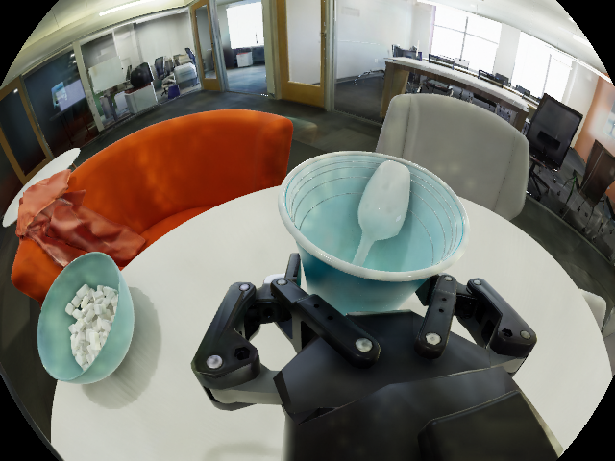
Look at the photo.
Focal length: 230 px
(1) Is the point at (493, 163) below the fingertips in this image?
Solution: no
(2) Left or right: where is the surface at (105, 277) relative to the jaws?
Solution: left
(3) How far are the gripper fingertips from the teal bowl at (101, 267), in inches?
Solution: 13
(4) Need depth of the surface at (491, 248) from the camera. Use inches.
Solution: 12
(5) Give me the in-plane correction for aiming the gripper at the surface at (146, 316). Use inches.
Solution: 9 left / 4 down
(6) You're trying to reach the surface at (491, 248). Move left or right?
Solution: right
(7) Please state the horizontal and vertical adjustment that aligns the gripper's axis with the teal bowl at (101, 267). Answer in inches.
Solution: 13 left / 2 down
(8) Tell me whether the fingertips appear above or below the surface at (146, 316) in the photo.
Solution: above
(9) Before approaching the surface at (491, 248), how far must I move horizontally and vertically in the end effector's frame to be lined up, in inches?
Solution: 10 right / 2 down
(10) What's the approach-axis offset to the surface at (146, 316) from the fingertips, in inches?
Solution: 1
